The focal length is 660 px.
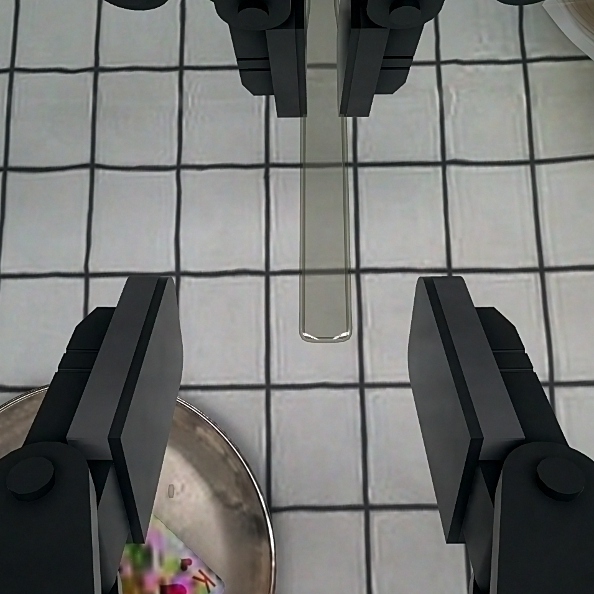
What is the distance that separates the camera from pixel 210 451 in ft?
0.84

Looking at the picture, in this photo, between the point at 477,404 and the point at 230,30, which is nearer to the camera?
the point at 477,404

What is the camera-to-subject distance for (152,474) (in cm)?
9.7

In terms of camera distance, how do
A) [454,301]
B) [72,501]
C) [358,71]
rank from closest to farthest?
1. [72,501]
2. [454,301]
3. [358,71]

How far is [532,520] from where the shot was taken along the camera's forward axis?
0.228 feet

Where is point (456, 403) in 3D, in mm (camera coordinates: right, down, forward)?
(21, 14, 87)

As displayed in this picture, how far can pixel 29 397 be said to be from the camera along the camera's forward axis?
0.834ft

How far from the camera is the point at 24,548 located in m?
0.07

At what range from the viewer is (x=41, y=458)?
74 millimetres

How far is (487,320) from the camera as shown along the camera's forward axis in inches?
4.11

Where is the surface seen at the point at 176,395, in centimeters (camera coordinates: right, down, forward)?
(-2.1, 1.7, 11.5)

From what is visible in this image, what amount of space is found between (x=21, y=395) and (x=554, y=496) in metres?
0.23

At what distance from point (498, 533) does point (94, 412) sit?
0.163ft

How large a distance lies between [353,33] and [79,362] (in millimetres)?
71

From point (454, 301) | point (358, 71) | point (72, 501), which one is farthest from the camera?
point (358, 71)

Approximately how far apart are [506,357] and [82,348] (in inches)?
2.49

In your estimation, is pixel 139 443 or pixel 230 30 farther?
pixel 230 30

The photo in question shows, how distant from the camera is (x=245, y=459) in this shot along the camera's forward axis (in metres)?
0.25

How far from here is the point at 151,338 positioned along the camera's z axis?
0.10 meters

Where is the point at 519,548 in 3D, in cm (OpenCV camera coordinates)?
(2.3, 2.5, 6.7)

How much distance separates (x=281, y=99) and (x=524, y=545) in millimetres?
99

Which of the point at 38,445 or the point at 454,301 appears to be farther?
the point at 454,301
